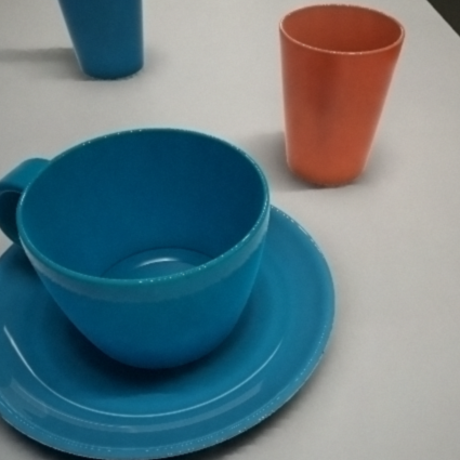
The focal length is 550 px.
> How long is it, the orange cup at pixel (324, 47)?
approximately 6.3 cm
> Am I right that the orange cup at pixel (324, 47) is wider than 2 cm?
yes
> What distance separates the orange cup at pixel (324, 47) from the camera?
approximately 20.3 cm
